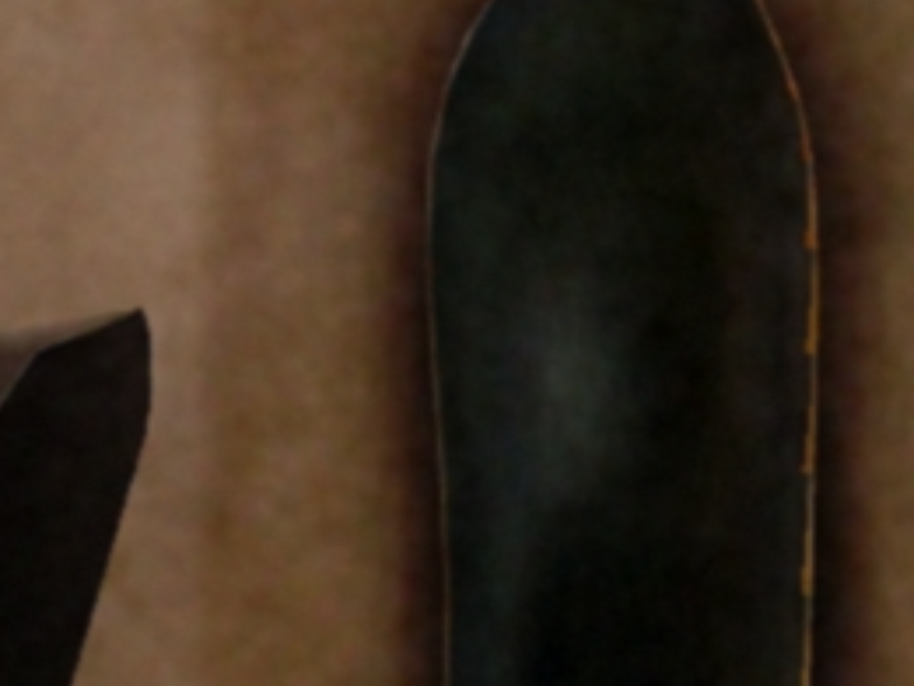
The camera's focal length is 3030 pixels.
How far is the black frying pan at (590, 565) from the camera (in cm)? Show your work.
Actual size ≈ 2.9 cm
Edge pixels: (431, 355), (815, 355)
Size in pixels = 815 − 431 = 384 px
Depth = focal length × actual size / size in pixels = 3030 × 2.9 / 384 = 22.9 cm
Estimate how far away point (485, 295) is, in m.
0.231
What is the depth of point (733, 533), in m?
0.226
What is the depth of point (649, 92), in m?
0.234
